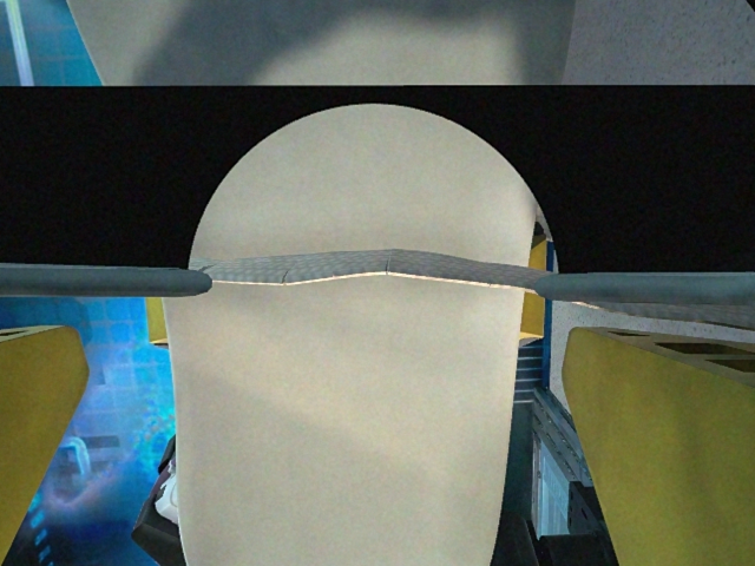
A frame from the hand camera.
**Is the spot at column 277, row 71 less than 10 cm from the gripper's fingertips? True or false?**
true

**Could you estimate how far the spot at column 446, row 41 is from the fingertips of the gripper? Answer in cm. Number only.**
7

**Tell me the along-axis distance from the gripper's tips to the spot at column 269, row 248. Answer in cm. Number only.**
1

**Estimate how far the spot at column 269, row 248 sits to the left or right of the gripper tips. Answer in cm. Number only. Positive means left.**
1

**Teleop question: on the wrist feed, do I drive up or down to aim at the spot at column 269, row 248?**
up

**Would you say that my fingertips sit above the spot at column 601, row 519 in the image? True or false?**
true

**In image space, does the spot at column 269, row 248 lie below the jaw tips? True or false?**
false

